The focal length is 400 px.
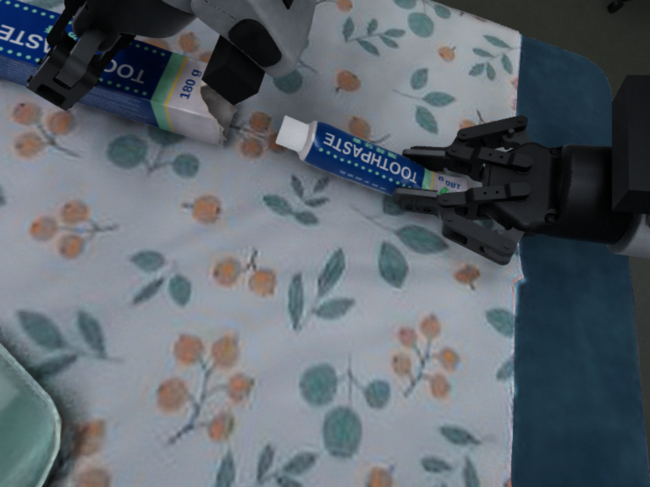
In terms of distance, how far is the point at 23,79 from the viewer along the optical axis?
0.321 m

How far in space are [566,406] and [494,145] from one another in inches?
9.36

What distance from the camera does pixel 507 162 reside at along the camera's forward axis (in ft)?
1.076

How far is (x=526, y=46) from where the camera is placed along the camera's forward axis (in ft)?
1.596

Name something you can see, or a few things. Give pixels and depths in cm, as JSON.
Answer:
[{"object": "blue toothpaste tube", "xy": [344, 153], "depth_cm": 33.8}]

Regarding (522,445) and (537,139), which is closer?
(522,445)

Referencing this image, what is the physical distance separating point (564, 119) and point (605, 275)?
18.3 cm

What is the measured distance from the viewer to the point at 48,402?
250mm

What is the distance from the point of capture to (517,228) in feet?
1.032

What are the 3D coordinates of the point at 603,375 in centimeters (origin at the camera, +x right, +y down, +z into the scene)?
(25.4, 12.1, 36.8)

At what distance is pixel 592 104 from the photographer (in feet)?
1.576

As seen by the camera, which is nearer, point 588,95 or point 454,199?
point 454,199

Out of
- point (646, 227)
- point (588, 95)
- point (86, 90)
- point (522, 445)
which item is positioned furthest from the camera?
point (588, 95)

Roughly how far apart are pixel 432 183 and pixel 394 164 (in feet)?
0.142

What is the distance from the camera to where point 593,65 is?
50.3cm

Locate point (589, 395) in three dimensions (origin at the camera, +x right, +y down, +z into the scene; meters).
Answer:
(0.235, 0.135, 0.359)

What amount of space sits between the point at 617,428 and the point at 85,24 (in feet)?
1.651

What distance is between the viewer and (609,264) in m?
0.410
